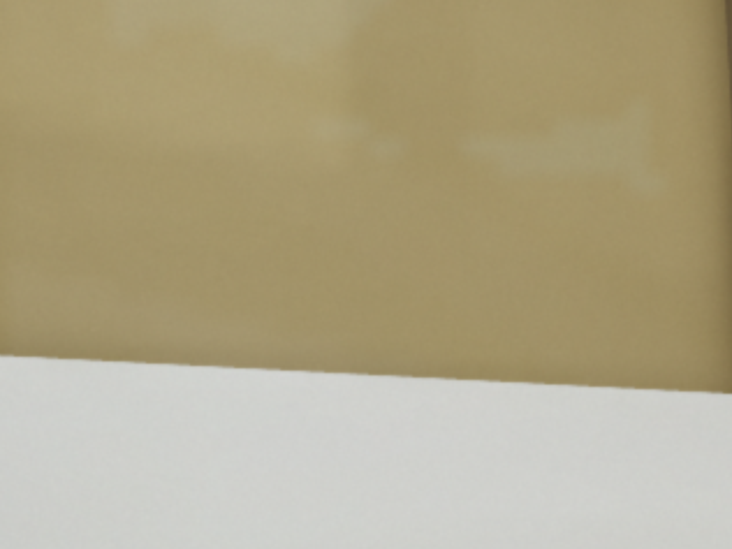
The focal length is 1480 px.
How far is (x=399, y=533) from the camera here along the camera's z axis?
0.252ft

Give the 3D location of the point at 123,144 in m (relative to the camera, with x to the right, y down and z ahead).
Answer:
(-0.035, -0.019, 0.212)

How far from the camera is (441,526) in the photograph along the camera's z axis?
78mm

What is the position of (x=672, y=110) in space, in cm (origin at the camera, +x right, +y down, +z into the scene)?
(5.6, -3.0, 27.0)

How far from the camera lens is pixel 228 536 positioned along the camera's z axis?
0.236ft

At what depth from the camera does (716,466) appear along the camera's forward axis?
89 mm

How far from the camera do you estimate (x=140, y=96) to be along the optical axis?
0.705 ft

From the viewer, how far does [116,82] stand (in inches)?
8.39

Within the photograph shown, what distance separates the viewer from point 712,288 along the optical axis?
269 millimetres

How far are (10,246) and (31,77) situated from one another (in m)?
0.024

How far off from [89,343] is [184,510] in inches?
5.42

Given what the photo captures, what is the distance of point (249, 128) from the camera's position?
223 mm

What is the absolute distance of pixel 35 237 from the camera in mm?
203

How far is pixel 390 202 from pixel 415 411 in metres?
0.157

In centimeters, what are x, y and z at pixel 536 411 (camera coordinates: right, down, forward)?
(0.9, 0.8, 8.3)
